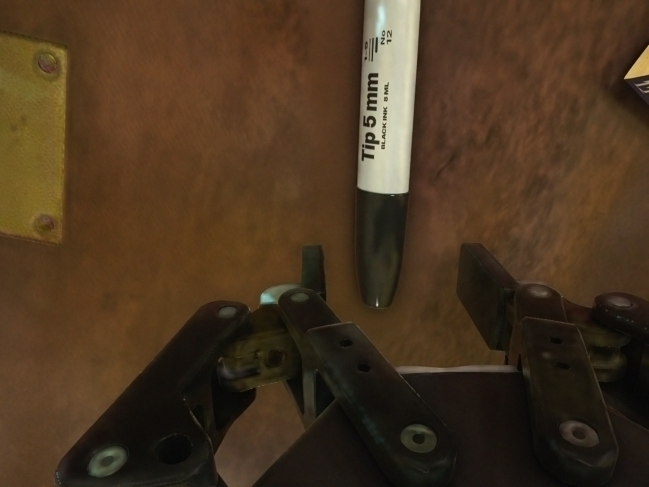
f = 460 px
Camera distance of the point at (76, 106)?
[A] 7 inches
[B] 14 inches
[A] 7 inches
Which has the larger distance to the camera, the point at (168, 62) or the point at (39, 316)?
[A] the point at (39, 316)
[B] the point at (168, 62)
[A] the point at (39, 316)
Taking 10 inches as the threshold, is the point at (534, 61) beyond it from the camera?
[A] Yes
[B] No
[B] No
How far from the camera would you say the point at (177, 315) is?
[A] 6 inches
[B] 8 inches
[B] 8 inches
camera to the point at (58, 135) distance pls
[A] 3 inches
[B] 4 inches
[C] 7 inches
[C] 7 inches
Would you say the point at (254, 38) sits under 5 inches away from the camera?
[A] Yes
[B] No
[B] No
Could you work out the distance between the point at (534, 61) and the point at (177, 315)?
[A] 7 inches
[B] 12 inches
[C] 20 inches
[A] 7 inches
So how far is the point at (58, 135) from the point at (168, 62)? Measure in inches.
2 inches
